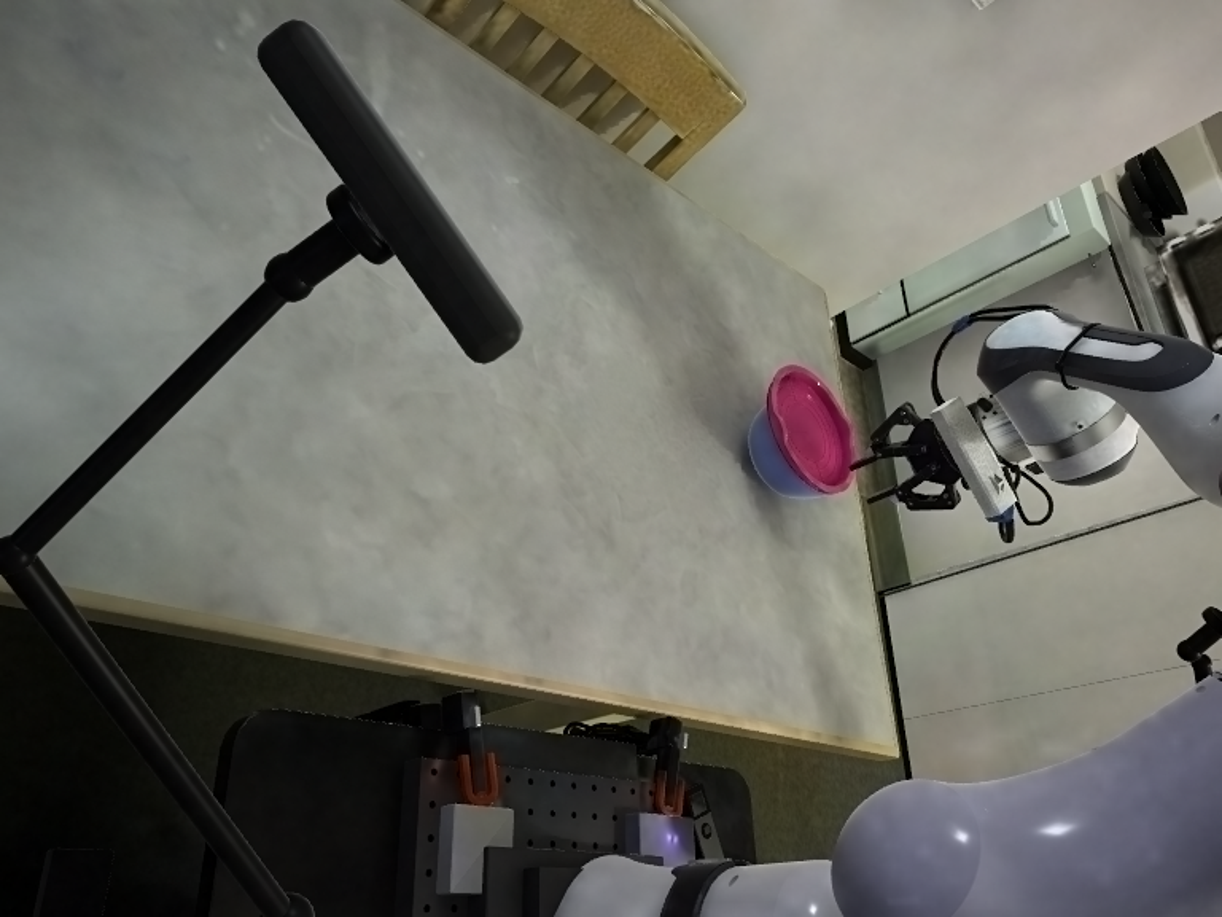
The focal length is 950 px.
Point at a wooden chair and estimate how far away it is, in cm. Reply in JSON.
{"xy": [689, 83], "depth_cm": 128.1}
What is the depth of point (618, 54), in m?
1.243
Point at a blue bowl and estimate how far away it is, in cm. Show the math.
Position in the image: (769, 459)
Endpoints: (751, 424), (806, 498)
Apparent span = √((806 - 751)² + (498 - 424)²) = 92 px
Physical span ≈ 11.7 cm
Depth = focal length · physical span / apparent span = 950 · 11.7 / 92 = 120.8 cm
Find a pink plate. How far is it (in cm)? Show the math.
Position in the image: (805, 411)
Endpoints: (775, 374), (847, 488)
Apparent span = √((847 - 775)² + (488 - 374)²) = 135 px
Physical span ≈ 17.7 cm
Depth = focal length · physical span / apparent span = 950 · 17.7 / 135 = 124.6 cm
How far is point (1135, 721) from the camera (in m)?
2.251
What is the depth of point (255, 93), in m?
0.891
